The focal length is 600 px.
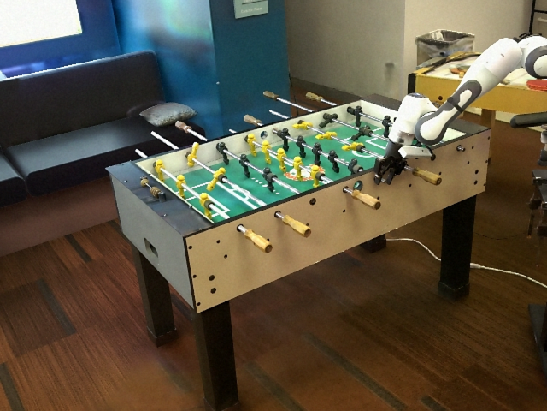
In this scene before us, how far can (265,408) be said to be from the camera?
7.769 feet

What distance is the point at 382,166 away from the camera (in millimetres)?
2208

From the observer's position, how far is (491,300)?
2891 millimetres

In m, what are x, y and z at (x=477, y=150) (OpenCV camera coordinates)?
(0.865, -0.234, 2.548)

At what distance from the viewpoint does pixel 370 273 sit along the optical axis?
10.385 ft

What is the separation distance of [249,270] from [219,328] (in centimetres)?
24.2

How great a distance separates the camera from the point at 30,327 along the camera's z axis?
2.95 m

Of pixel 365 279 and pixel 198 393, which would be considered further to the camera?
pixel 365 279

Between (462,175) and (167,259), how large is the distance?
50.95 inches

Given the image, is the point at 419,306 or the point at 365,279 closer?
the point at 419,306

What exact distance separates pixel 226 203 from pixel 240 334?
760 mm

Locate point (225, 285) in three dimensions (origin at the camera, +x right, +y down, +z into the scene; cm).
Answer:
(-16.4, 27.2, 204.3)

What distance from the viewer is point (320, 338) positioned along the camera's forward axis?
272.4 cm

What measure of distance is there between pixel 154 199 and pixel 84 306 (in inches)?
47.70

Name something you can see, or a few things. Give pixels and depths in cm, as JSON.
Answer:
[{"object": "foosball stick", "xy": [300, 142], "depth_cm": 262.4}]

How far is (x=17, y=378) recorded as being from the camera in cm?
262.8

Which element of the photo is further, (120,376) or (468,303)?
(468,303)

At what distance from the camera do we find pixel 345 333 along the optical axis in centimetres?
274.4
